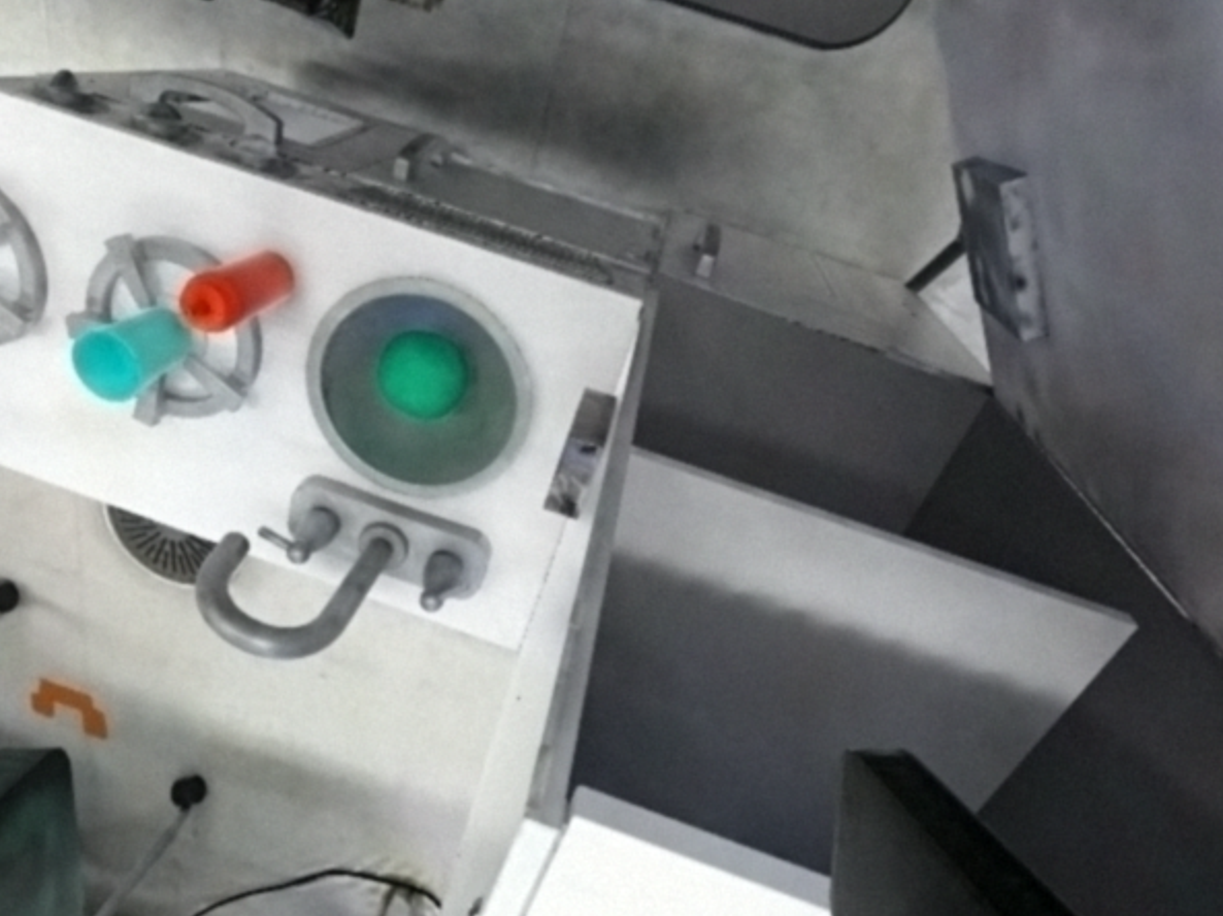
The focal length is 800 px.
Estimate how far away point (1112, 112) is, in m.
0.286
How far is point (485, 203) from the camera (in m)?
0.631
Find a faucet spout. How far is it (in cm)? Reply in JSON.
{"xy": [209, 595], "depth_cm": 48.5}
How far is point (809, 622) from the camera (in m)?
0.391
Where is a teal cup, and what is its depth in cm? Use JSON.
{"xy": [139, 343], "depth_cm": 51.0}
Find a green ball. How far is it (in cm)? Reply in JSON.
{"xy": [436, 378], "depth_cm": 56.3}
